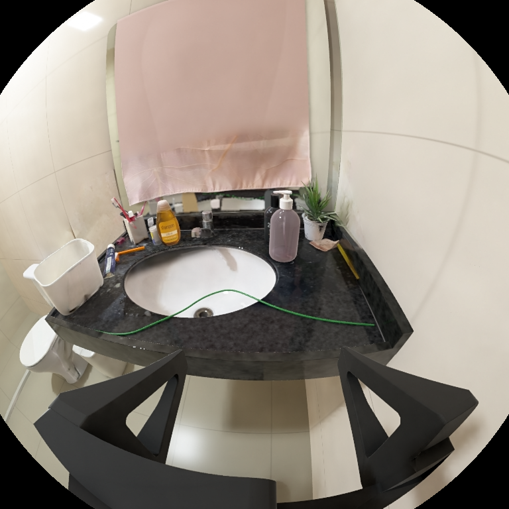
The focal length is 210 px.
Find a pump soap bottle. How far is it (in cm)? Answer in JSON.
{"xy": [278, 248], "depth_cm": 49.9}
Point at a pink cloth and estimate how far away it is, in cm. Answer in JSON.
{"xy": [215, 72], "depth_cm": 42.2}
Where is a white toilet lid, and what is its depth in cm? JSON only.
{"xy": [43, 345], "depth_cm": 67.3}
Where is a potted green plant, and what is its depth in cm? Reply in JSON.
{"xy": [316, 230], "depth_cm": 58.0}
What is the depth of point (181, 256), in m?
0.622
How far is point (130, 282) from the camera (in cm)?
51.6
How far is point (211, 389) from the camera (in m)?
1.003
